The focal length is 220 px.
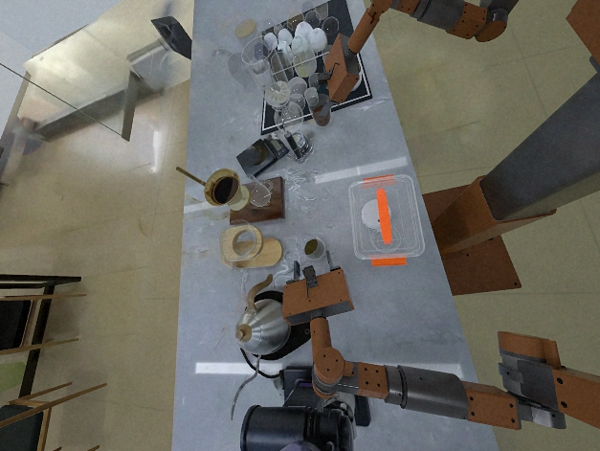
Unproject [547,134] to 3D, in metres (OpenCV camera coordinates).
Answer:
(0.431, -0.158, 0.373)

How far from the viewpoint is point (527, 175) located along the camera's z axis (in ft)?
1.415

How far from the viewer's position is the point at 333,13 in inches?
37.92

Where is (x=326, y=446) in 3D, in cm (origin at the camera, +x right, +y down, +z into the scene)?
(4.6, 38.2, 37.0)

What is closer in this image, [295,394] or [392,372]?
[392,372]

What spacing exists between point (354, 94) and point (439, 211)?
794mm

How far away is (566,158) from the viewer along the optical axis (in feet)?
1.151

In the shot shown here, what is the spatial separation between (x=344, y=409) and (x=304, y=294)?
0.734ft

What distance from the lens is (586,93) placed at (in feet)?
1.003

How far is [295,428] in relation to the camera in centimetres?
41.0

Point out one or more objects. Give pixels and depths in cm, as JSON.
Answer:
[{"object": "black digital scale", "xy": [268, 148], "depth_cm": 86.3}, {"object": "silver kettle", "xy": [271, 317], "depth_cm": 57.6}, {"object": "cream dripper", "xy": [235, 205], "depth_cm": 65.9}, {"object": "clear plastic container", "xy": [394, 211], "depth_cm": 54.0}]

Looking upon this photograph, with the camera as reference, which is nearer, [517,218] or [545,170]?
[545,170]

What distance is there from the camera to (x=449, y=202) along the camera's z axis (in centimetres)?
118.6

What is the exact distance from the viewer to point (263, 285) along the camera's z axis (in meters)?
0.603

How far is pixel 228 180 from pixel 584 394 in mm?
747

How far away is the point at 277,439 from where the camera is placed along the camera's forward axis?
40.8 cm

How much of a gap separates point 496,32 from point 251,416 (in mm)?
1088

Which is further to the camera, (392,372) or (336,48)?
(336,48)
